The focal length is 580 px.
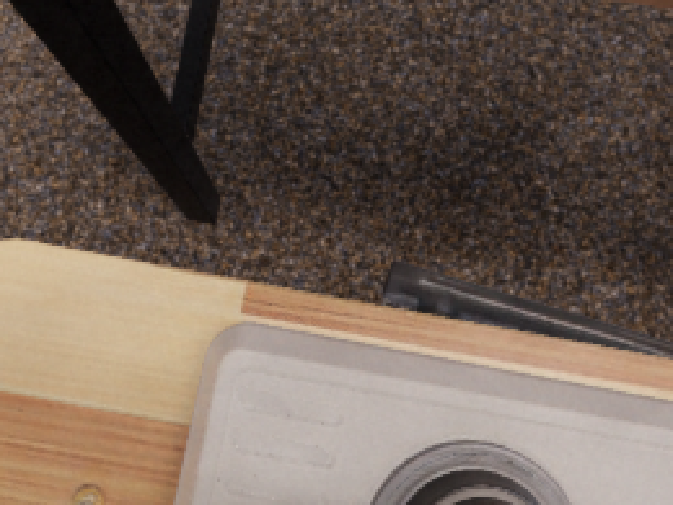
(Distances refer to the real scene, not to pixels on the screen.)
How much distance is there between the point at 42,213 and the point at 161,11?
292 millimetres

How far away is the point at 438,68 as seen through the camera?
748 mm

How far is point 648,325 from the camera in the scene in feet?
2.24

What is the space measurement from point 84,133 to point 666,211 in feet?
2.33

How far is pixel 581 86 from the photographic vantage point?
748 mm

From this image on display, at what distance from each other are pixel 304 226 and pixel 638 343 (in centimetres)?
52.4

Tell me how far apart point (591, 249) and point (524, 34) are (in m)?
0.28

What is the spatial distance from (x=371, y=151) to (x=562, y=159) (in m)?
0.23

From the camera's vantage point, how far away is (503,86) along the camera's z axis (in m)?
0.74

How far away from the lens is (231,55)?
74.5cm

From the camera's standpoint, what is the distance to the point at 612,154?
0.73m

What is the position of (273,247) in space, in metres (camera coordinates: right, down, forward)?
(-0.076, -0.002, 0.692)

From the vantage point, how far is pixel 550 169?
2.373 ft

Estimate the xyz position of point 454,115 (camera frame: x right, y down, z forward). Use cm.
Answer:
(14.3, -16.2, 73.5)

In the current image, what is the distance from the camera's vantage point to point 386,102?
29.00 inches

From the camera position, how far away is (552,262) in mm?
697

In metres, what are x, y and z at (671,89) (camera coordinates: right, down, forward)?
(0.410, -0.194, 0.751)
